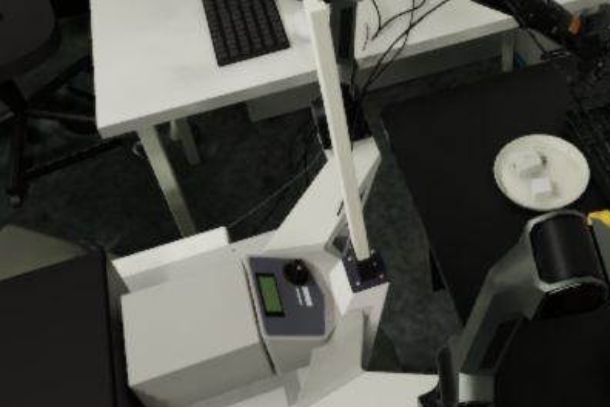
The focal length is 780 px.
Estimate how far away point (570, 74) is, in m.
1.727
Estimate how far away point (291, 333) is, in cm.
120.8
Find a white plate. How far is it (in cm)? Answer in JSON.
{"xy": [564, 161], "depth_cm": 155.5}
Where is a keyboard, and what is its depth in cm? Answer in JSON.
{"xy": [233, 8], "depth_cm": 177.9}
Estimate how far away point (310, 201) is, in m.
1.440
